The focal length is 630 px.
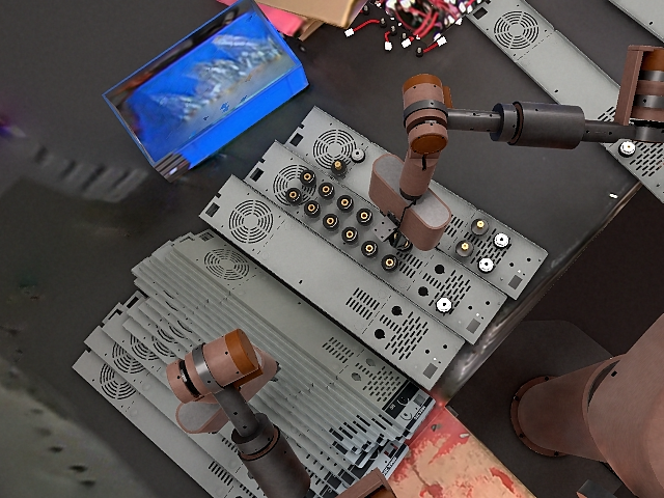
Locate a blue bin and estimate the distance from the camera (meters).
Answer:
(219, 58), 1.269 meters

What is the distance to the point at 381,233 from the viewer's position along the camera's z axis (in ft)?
3.285

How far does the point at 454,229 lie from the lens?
1.166 m

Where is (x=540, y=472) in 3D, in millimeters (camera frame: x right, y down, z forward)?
(558, 599, 1693)

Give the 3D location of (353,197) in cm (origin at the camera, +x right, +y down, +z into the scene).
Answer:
(4.0, -9.8, 120.0)

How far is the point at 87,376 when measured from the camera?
120.1 centimetres

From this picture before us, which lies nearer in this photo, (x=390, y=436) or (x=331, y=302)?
(x=390, y=436)

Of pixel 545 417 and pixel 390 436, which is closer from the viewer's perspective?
pixel 390 436

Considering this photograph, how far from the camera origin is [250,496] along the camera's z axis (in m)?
1.097

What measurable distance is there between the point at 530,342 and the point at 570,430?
69.6cm

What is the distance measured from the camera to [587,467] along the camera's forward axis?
1.679 meters

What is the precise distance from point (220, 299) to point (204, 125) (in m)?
0.359

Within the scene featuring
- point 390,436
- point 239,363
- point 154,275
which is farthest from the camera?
point 154,275

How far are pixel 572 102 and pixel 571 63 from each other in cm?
8.2

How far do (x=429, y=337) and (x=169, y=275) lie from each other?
1.593 ft

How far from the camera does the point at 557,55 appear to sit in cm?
122.6

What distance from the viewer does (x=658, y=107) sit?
0.846m

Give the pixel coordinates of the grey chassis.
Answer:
[509, 283]

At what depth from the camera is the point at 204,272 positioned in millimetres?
1149
